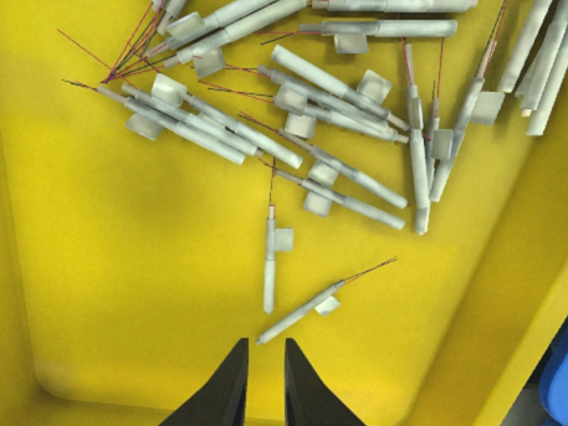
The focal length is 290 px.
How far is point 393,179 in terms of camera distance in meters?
0.13

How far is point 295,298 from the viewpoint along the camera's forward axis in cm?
14.4

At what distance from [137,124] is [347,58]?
0.08m

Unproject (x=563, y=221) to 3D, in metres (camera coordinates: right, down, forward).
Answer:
(0.106, 0.003, 0.112)

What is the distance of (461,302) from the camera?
0.15 m

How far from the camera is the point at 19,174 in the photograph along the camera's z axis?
0.12 metres

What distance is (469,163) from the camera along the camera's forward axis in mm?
126

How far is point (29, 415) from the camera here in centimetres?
14.8

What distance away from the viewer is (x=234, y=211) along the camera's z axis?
128mm

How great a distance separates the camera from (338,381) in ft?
0.54

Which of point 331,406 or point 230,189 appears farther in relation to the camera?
point 230,189

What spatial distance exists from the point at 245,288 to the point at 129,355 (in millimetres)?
76

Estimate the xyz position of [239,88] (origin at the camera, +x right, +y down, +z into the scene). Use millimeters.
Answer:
(-18, -48, 112)

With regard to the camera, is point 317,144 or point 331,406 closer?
point 331,406

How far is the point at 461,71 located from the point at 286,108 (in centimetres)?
7.0

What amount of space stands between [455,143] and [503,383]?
0.11 m

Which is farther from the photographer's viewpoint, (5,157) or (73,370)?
(73,370)

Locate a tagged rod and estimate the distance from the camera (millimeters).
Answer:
(284, 242), 131 millimeters
